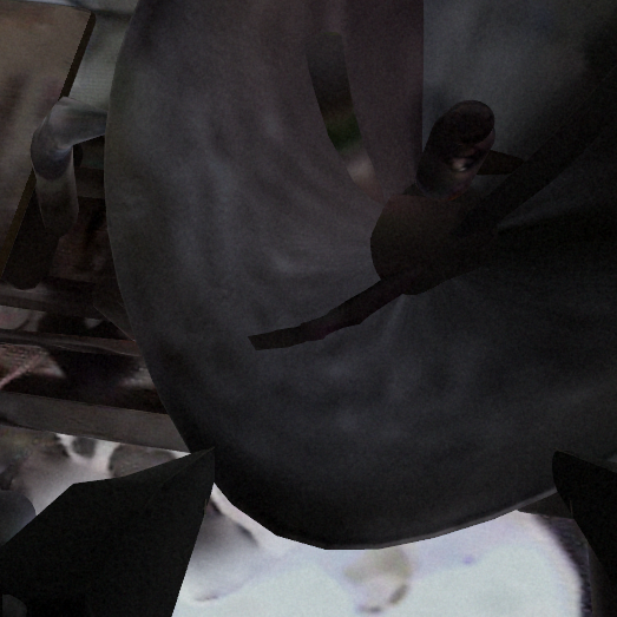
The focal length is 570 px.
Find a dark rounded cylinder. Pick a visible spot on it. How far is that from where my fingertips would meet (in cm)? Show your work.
Where the fingertips would meet: at (379, 453), depth ≈ 11.2 cm
Dark rounded cylinder: at (464, 130), depth ≈ 25.5 cm
Ahead = object depth - fingertip depth = 25.5 - 11.2 = 14.3 cm
Right of the fingertips ≈ 5.0 cm
Down from the fingertips ≈ -10.0 cm
Distance = sqrt(ahead^2 + right^2 + down^2) = sqrt(14.3^2 + 5.0^2 + (-10.0)^2) = 18.2 cm
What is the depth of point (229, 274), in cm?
22.5
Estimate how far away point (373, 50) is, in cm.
30.5
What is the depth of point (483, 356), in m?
0.256
